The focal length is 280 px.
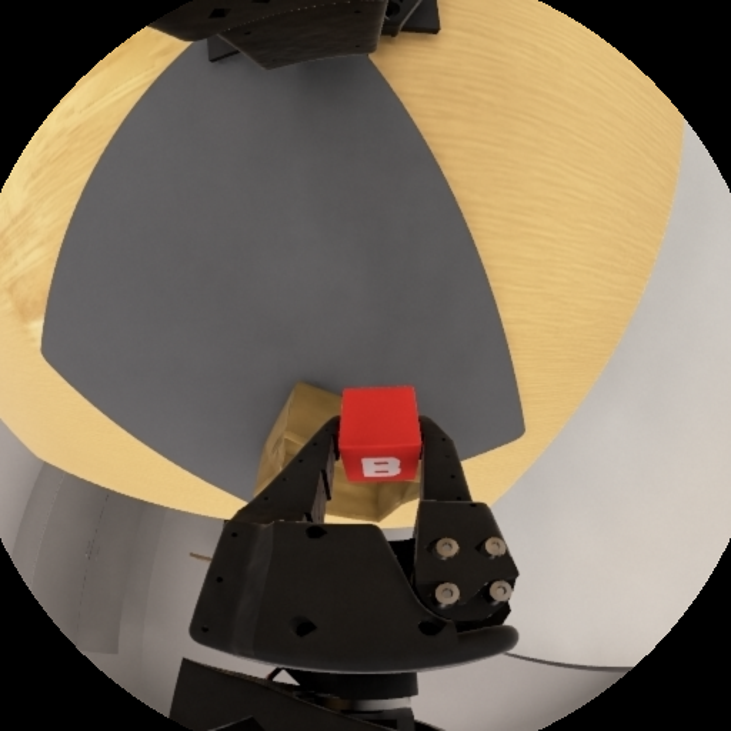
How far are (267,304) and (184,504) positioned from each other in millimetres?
517

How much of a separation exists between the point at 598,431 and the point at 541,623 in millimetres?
535

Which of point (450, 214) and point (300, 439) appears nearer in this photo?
point (450, 214)

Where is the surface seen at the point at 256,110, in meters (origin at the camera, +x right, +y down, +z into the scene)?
(-0.048, -0.111, 0.079)

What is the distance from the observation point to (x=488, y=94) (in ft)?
0.24

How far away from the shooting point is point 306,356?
0.574ft

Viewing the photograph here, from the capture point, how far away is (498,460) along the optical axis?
295 millimetres

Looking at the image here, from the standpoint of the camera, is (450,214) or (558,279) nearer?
(450,214)

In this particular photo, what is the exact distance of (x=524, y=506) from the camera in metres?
0.62

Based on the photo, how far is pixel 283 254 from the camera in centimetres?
12.9

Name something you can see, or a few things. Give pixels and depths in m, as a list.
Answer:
- red cube (391, 414): 0.104 m
- dark grey mat (224, 273): 0.133 m

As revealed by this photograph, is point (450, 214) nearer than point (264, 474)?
Yes

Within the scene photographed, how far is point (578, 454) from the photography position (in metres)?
0.44

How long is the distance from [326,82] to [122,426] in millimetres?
373

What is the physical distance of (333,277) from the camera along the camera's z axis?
0.457ft

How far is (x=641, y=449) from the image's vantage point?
0.27m

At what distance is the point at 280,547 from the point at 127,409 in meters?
0.29

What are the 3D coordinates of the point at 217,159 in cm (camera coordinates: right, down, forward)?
(-6.9, -9.6, 9.2)
